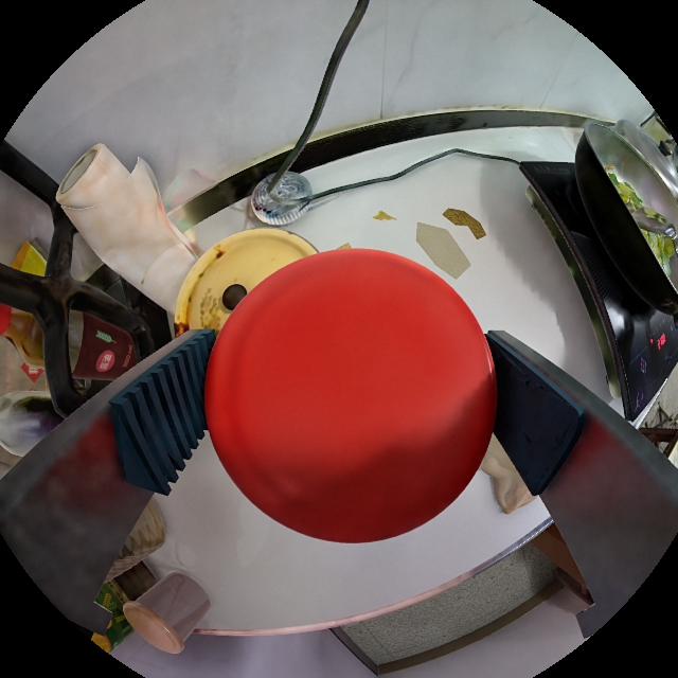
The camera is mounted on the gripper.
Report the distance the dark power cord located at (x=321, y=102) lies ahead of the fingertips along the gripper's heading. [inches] about 3.9 inches
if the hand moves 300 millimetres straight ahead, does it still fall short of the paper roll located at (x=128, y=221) no
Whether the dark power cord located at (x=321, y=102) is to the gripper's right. no
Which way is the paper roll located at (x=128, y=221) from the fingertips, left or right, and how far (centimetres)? left: 21.5 centimetres
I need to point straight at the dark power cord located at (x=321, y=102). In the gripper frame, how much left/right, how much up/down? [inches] left: 0.6 inches, up: 5.1 inches
